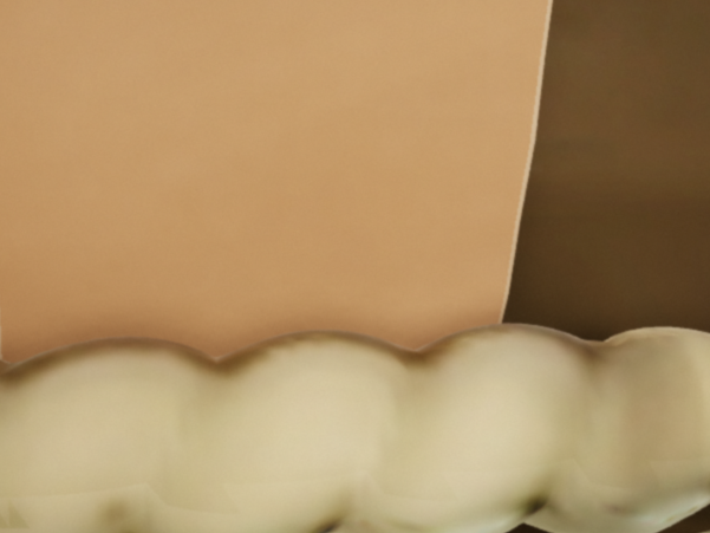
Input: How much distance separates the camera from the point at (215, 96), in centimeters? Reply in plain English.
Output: The point at (215, 96) is at a depth of 9.2 centimeters.
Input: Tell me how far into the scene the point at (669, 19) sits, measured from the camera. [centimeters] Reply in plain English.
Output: The estimated depth of the point at (669, 19) from the camera is 13.9 centimeters.
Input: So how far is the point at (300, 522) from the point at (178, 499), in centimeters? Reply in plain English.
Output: The direct distance between the point at (300, 522) and the point at (178, 499) works out to 1.1 centimeters.
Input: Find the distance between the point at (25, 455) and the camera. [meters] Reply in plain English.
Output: From where the picture was taken, the point at (25, 455) is about 0.087 meters away.
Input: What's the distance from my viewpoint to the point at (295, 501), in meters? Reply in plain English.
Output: The camera sees the point at (295, 501) at a depth of 0.091 meters.
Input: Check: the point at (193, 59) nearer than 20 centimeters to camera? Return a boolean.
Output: true
